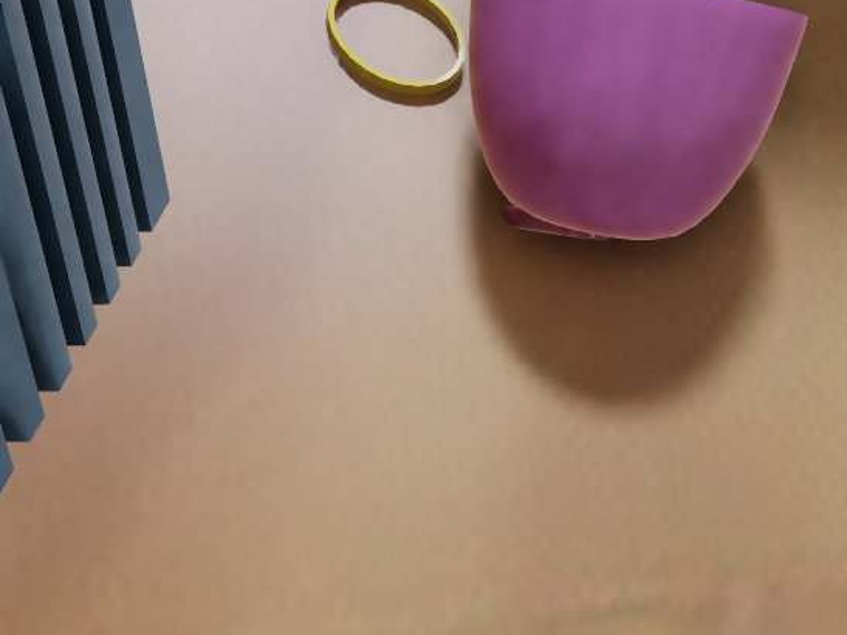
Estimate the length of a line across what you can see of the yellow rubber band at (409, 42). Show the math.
Real size ≈ 1.8 cm
Edges: (330, 2), (461, 68)
Size in pixels = √((461 - 330)² + (68 - 2)²) = 147 px
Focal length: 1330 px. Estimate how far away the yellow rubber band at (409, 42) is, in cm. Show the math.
Depth = focal length · real size / size in pixels = 1330 · 1.8 / 147 = 16.3 cm
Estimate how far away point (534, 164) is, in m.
0.138
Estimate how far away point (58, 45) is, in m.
0.069
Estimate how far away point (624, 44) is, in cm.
13.0
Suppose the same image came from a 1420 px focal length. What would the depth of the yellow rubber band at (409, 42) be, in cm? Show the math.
Depth = focal length · real size / size in pixels = 1420 · 1.8 / 147 = 17.4 cm
